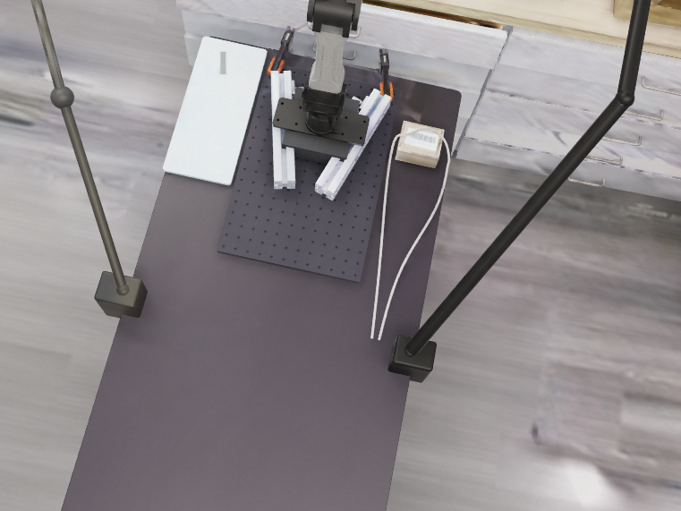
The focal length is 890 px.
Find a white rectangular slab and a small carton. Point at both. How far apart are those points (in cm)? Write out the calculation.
White rectangular slab: at (198, 130), depth ≈ 194.2 cm
Small carton: at (427, 150), depth ≈ 192.4 cm
Difference across the image ≈ 49.8 cm
Depth difference = 194.2 − 192.4 = 1.8 cm
Distance = √(difference across the image² + depth difference²) = √(49.8² + 1.8²) = 49.8 cm
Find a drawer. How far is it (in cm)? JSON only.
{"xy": [655, 133], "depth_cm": 231.8}
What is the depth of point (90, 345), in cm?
248.1
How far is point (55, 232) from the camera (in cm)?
258.8
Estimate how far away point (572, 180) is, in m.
2.599
